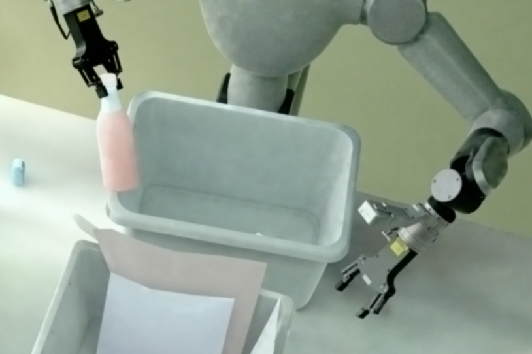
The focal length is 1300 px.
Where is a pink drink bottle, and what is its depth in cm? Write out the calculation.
Location: (114, 166)
Opposite edges: (109, 88), (121, 192)
Apparent size = sqrt((121 - 109)^2 + (192 - 88)^2) = 105 px
Physical size: about 18.4 cm
Distance = focal length * physical size / apparent size = 1300 * 18.4 / 105 = 227.8 cm
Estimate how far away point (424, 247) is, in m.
2.190
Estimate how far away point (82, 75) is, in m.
2.172
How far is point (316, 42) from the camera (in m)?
2.371
